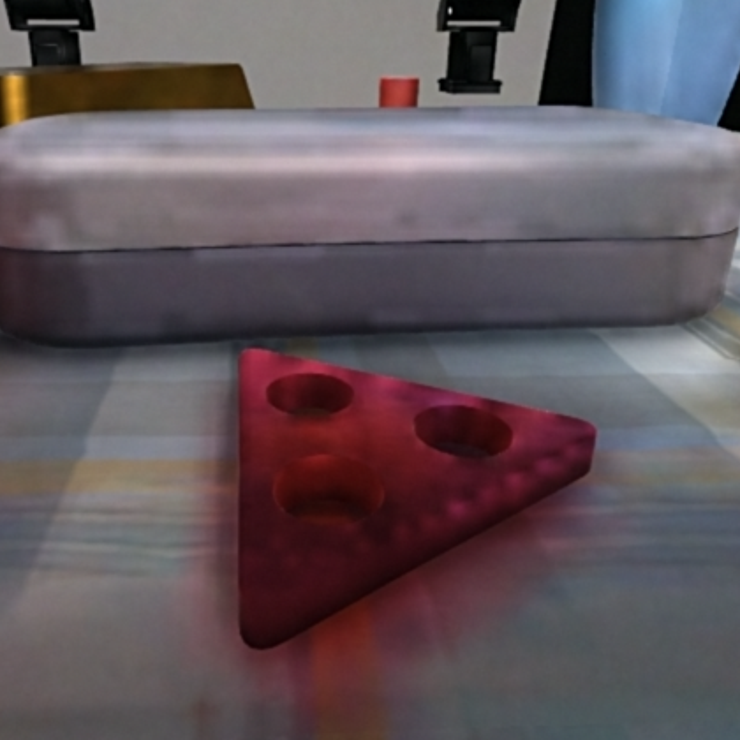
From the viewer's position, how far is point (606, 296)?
13.5 cm

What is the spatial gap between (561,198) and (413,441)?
0.202 ft

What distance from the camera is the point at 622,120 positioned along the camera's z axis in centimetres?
14.9

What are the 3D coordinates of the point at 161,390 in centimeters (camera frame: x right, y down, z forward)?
(-3.4, 0.3, 10.7)

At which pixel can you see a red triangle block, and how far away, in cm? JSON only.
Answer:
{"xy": [381, 434], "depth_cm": 8.9}

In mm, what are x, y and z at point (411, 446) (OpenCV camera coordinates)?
(5, 9, 87)

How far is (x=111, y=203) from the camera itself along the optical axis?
0.349 feet

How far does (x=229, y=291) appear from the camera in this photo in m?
0.12

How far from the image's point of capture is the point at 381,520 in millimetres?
74

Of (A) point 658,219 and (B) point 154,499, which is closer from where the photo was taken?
(B) point 154,499

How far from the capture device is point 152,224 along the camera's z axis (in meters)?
0.11

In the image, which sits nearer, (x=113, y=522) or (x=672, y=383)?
(x=113, y=522)

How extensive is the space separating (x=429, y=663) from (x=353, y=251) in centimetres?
7.3

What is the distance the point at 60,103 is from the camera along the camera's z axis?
0.18m

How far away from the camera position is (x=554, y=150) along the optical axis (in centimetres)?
12.2

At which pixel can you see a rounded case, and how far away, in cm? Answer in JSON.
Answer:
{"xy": [437, 222], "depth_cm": 12.1}

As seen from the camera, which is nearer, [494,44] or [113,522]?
[113,522]

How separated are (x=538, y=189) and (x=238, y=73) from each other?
20.3cm

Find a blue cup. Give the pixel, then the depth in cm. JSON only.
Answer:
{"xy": [652, 34], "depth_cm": 32.2}

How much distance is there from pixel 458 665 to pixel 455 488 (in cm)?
1.9
